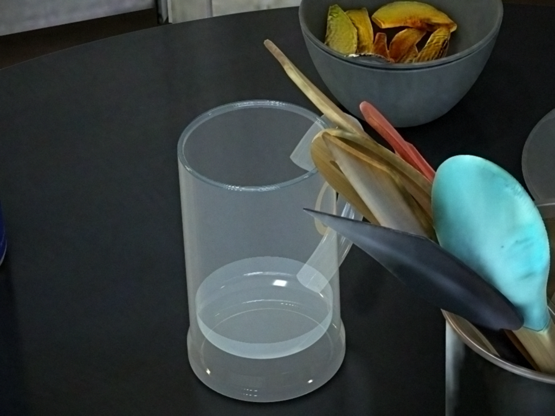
Estimate the real-world distance between the yellow food slices at pixel (351, 26) and the silver utensil at pixel (367, 57). In meters, please. -> approx. 0.13 m
Please report the distance between the lens and the wooden utensil at pixel (369, 175). In meters, please. -> approx. 0.92 m
Of the point at (79, 269) and the black turner at pixel (438, 278), which one is farther from the camera? -> the point at (79, 269)
How much is the distance from the black turner at pixel (438, 278) to the wooden utensil at pixel (369, 175) in meters? -> approx. 0.06 m
What is the depth value of the point at (526, 321) in meters? -> approx. 0.93 m
